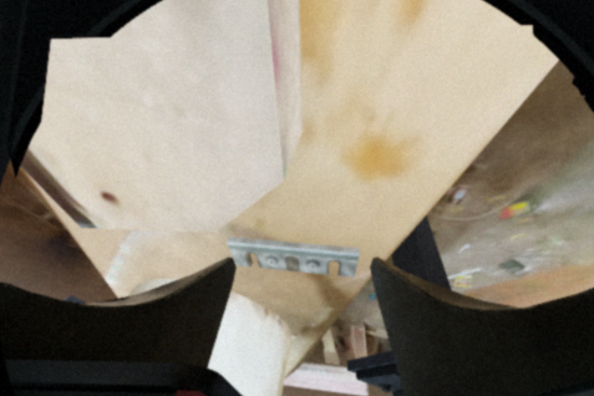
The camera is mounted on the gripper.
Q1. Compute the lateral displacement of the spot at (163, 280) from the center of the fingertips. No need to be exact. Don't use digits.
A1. left by twelve centimetres

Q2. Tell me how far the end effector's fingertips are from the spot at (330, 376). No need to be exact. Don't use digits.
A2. forty-two centimetres

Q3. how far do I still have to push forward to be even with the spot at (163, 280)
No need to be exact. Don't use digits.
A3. two centimetres

